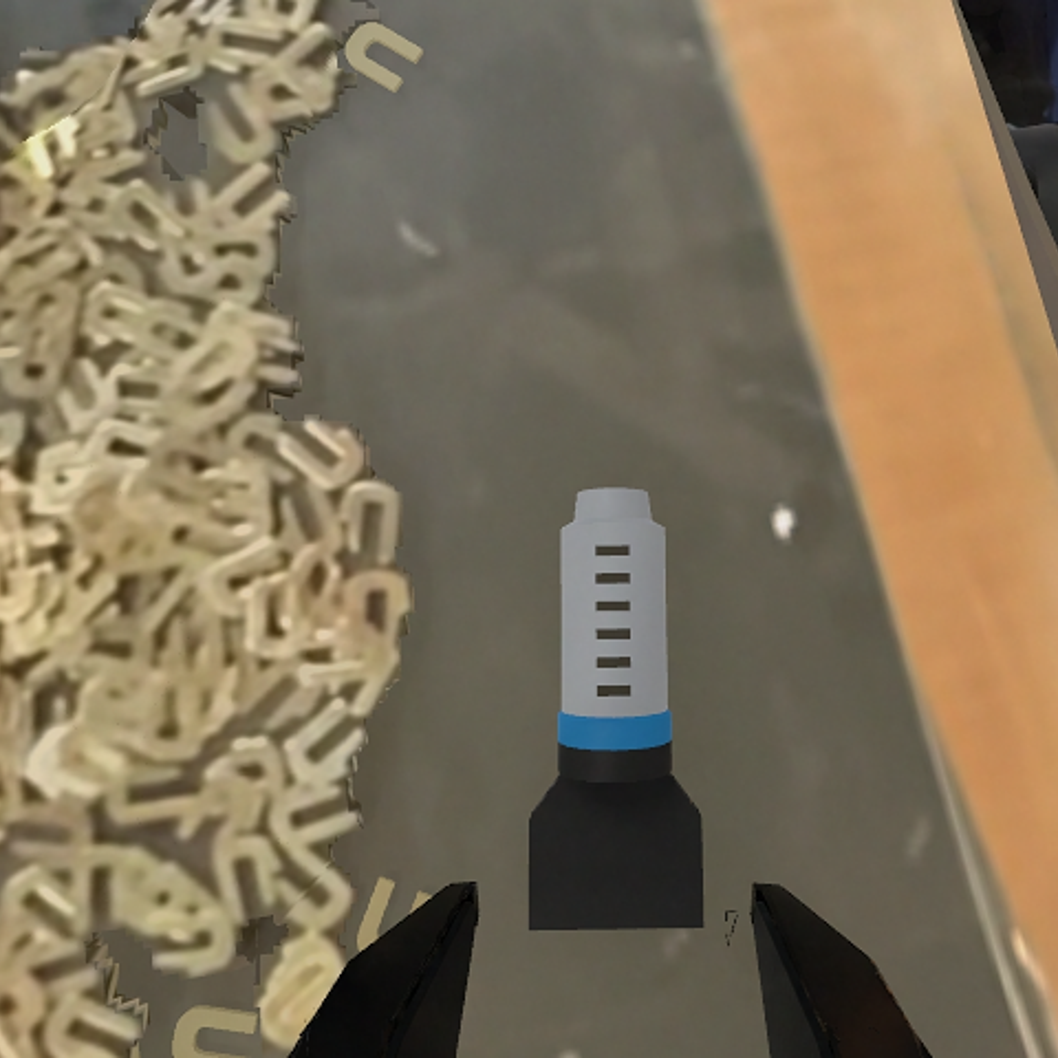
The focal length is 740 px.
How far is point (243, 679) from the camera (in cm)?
10.1
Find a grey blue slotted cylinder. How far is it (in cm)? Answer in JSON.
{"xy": [600, 827], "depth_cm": 9.8}
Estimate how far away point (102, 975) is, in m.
0.098
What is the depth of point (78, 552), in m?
0.101
